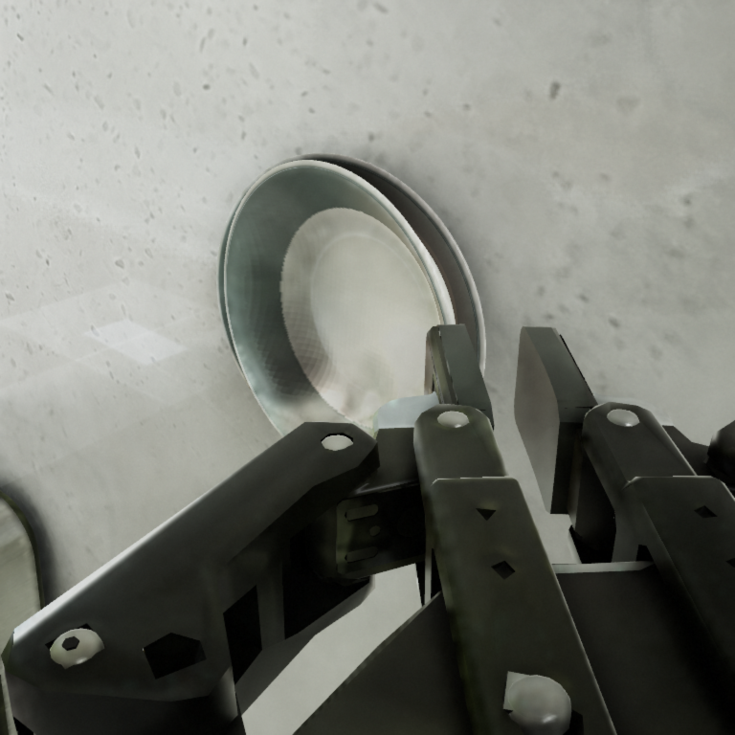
Please report the distance between the lens and the point at [583, 65]. Answer in millimetres. 184 mm from the camera.
Please report the distance between the lens and the point at [0, 207]. Answer in millimetres. 339 mm from the camera.
Please report the distance between the lens and the point at [176, 322]. Answer in millimetres. 297 mm from the camera.
